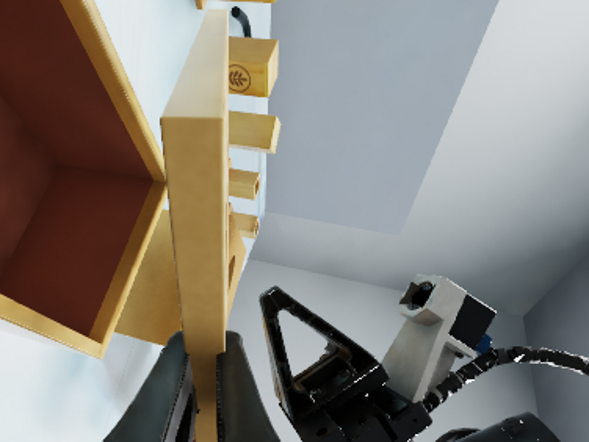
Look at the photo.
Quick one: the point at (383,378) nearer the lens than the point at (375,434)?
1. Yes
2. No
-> 2.
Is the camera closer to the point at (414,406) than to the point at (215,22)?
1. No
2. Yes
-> 1.
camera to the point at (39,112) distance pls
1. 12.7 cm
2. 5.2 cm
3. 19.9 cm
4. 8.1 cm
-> 3.
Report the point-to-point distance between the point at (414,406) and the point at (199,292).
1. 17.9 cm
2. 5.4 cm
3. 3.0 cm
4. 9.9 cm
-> 1.
